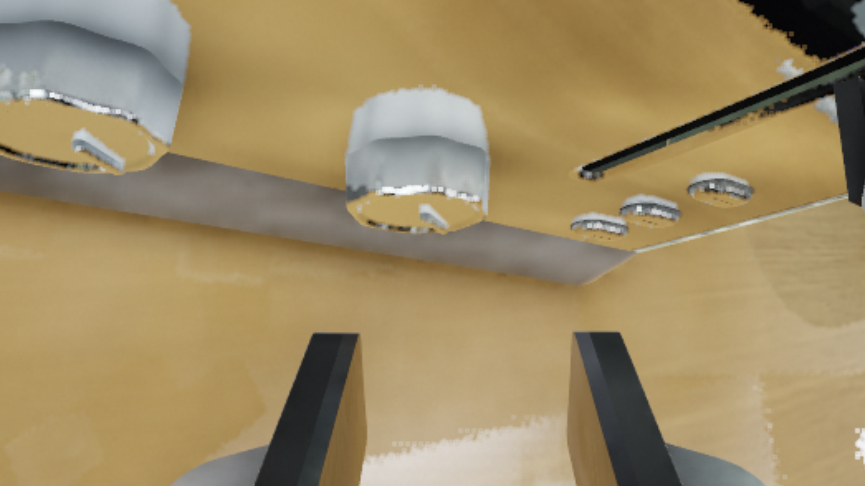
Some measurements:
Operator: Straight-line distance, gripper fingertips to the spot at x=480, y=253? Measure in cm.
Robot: 7.2 cm
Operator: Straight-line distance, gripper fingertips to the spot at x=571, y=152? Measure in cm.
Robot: 4.5 cm
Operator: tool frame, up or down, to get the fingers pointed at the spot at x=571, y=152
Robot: up
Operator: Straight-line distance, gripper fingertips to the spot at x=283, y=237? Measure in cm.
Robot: 6.5 cm
